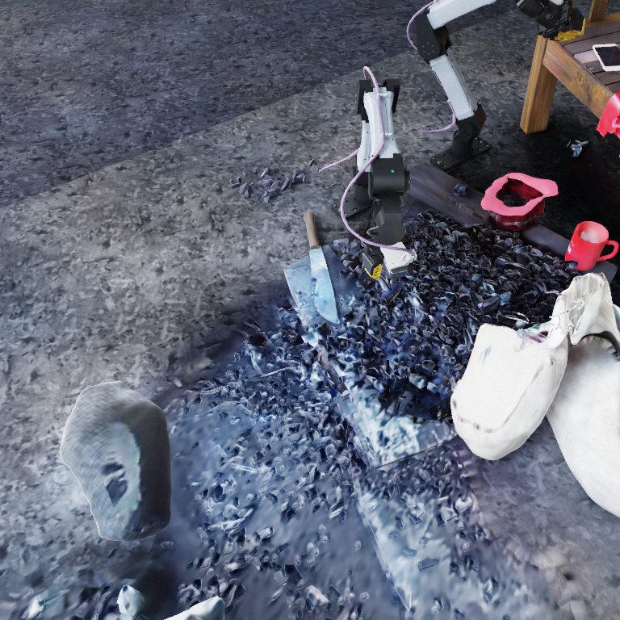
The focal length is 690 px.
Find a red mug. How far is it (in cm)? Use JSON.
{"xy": [584, 253], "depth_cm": 165.0}
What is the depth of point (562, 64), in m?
1.896
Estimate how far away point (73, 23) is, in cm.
278.8
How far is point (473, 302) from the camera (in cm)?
154.9
